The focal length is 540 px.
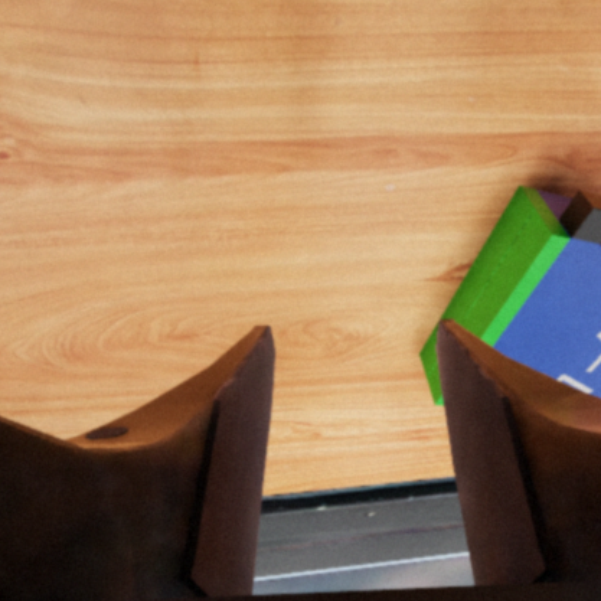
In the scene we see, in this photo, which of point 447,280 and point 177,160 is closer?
point 177,160

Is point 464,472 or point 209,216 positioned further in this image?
point 209,216

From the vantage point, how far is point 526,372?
0.307ft

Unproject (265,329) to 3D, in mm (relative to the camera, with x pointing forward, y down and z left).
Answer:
(140, 8, 9)

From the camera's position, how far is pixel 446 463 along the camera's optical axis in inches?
14.98

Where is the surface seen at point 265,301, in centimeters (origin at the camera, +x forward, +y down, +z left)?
(26.1, 0.1, 1.6)

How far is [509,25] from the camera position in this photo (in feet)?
0.61

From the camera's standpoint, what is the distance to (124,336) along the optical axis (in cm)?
27.0

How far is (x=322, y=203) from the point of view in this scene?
0.23 metres

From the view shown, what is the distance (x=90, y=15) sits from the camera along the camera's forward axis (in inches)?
7.00

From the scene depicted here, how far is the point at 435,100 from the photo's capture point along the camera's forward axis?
0.20 m

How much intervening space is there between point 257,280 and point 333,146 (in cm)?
7.3

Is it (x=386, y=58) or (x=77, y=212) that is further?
(x=77, y=212)

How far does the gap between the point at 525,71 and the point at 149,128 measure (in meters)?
0.14

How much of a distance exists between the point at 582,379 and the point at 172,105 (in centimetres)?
22.8

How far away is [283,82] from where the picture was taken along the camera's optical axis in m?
0.19

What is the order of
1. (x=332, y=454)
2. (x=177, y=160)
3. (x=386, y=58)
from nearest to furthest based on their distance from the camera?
(x=386, y=58), (x=177, y=160), (x=332, y=454)

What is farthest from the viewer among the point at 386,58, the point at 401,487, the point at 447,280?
the point at 401,487

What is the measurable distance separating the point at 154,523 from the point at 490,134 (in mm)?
196

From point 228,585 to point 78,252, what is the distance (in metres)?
0.18

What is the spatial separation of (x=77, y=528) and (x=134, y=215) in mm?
191

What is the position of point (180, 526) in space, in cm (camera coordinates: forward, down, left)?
(7.4, 3.2, 1.7)

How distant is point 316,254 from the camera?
244mm
